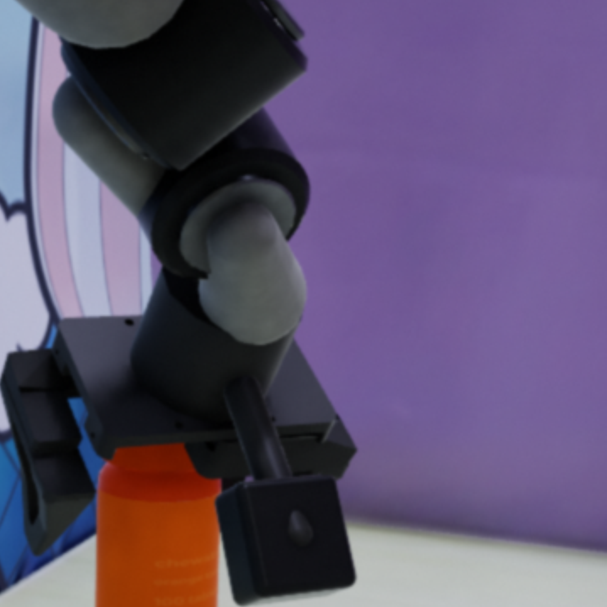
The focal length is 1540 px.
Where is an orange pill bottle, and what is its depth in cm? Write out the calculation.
Position in the image: (137, 550)
Edges: (96, 566), (218, 569)
Span in pixels = √((218 − 96)² + (569 − 566)²) = 122 px
True span ≈ 5.2 cm
Distance from the camera = focal length × true span / span in pixels = 1540 × 5.2 / 122 = 65.6 cm
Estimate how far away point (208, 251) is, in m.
0.518
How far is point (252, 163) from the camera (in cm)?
50.3
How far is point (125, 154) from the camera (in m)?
0.495
